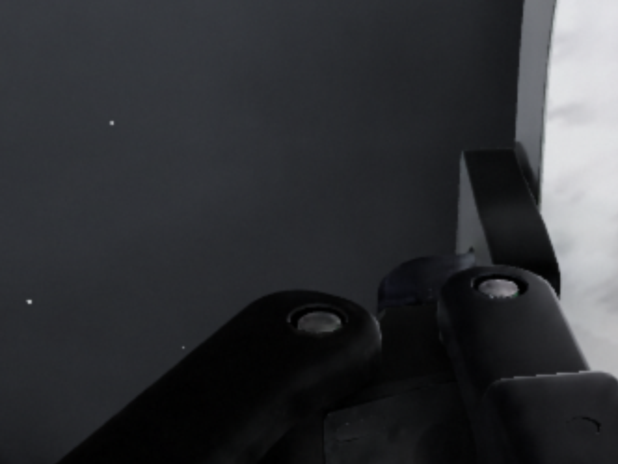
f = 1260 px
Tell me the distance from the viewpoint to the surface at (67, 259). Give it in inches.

8.3 inches

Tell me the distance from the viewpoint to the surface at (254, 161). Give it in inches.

7.9 inches

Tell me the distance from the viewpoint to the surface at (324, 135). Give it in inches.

7.8 inches

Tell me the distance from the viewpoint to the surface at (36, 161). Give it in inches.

8.1 inches

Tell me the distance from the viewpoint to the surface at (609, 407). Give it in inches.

3.9 inches

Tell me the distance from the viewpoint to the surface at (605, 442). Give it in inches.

3.7 inches

